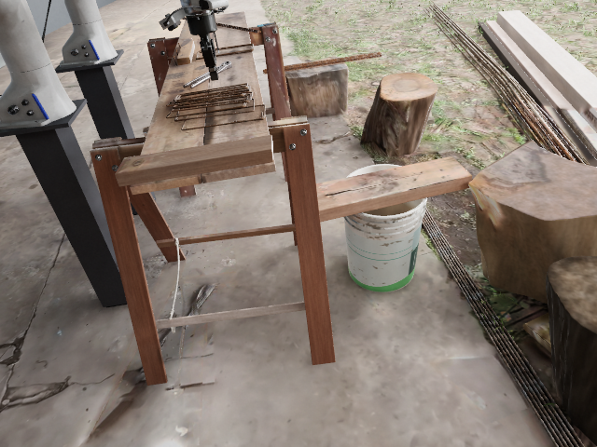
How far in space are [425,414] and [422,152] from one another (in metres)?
1.585

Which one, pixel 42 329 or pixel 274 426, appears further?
pixel 42 329

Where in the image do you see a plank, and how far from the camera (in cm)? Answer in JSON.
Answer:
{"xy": [357, 199], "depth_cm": 144.1}

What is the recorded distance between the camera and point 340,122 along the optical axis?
2909 millimetres

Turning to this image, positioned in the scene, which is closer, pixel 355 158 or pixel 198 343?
pixel 198 343

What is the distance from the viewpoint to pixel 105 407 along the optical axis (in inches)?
55.25

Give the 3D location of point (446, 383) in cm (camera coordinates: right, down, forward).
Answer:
(44.5, 48.2, 137.2)

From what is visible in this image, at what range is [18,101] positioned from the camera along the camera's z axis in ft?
4.155

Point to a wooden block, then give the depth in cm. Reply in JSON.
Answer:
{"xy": [187, 47], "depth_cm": 176.2}

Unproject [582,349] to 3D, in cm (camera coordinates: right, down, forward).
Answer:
(68.8, 30.6, 110.3)

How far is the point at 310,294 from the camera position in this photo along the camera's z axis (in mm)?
1392

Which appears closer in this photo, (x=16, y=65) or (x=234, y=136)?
(x=234, y=136)

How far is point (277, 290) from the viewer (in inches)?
68.40

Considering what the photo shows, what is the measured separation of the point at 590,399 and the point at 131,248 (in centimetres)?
129.1

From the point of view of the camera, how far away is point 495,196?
1.396 meters

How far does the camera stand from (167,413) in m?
1.368

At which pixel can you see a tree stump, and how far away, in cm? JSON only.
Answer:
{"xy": [392, 103], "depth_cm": 230.0}

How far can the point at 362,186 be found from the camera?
1.500 meters

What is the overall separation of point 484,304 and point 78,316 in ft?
4.896

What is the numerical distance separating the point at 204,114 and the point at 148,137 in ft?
0.562
